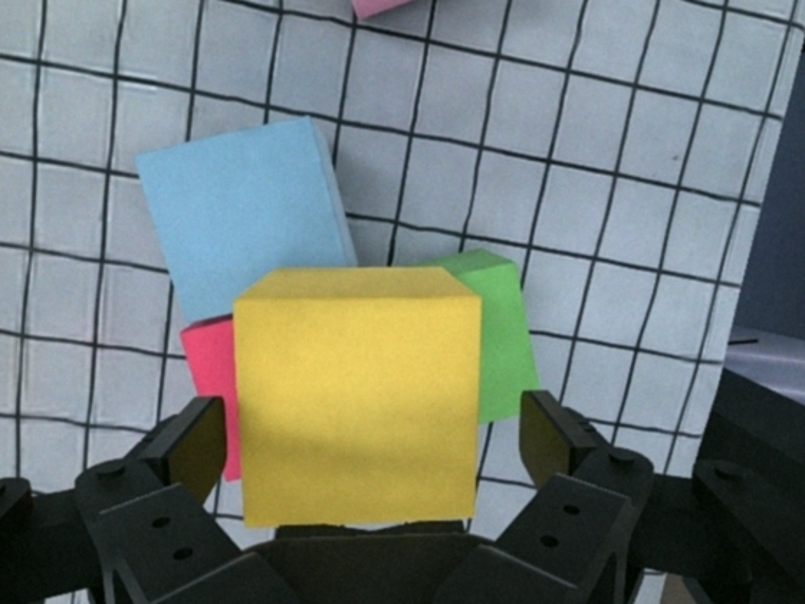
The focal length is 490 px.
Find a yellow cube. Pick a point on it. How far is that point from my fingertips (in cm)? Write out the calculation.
Where the fingertips would meet: pixel (375, 415), depth ≈ 14.9 cm
Yellow cube: pixel (325, 424), depth ≈ 14.4 cm
Forward = object depth − fingertip depth = 14.4 − 14.9 = -0.5 cm
Right of the fingertips ≈ -1.4 cm
Down from the fingertips ≈ 0.1 cm
Straight-line distance = √(forward² + right² + down²) = √((-0.5)² + (-1.4)² + 0.1²) = 1.5 cm
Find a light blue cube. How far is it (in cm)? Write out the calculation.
Location: (212, 186)
Edges: (158, 240), (338, 193)
Size in pixels = √((338 − 158)² + (240 − 193)²) = 186 px
Real size ≈ 7.7 cm
Depth = focal length × real size ÷ size in pixels = 490 × 7.7 ÷ 186 = 20.3 cm
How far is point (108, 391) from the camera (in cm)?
27.8
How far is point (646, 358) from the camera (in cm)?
29.2
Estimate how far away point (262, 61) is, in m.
0.26
